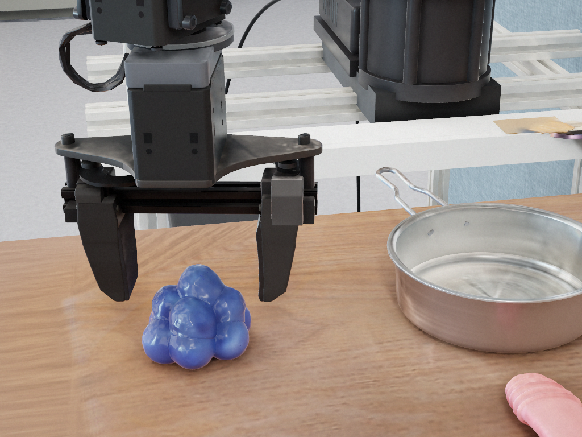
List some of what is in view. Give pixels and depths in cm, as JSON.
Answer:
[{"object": "blue grapes", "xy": [215, 310], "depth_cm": 41.6}, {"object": "silver metal pan", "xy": [453, 275], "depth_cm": 48.8}]

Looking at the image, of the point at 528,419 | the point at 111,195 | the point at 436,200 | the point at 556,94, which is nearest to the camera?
the point at 528,419

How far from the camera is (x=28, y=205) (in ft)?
7.066

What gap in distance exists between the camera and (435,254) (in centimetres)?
49.6

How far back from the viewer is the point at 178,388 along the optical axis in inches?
15.93

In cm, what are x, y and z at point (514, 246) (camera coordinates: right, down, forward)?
(11.0, 1.4, 49.8)

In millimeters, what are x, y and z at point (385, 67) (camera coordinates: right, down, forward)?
(62, -100, 672)

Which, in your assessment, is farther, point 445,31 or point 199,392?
point 445,31

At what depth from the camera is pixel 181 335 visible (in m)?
0.408

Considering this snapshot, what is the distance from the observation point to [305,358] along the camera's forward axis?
16.71 inches

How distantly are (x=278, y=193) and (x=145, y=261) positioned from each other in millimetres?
142

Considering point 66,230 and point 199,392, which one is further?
point 66,230

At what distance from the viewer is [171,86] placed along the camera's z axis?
0.347 m

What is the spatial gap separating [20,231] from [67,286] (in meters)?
1.612

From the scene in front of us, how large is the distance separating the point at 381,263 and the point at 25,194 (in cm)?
181.6

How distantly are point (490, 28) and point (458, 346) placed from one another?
32.8 cm

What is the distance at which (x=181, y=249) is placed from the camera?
0.520m

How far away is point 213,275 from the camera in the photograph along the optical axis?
41.8 centimetres
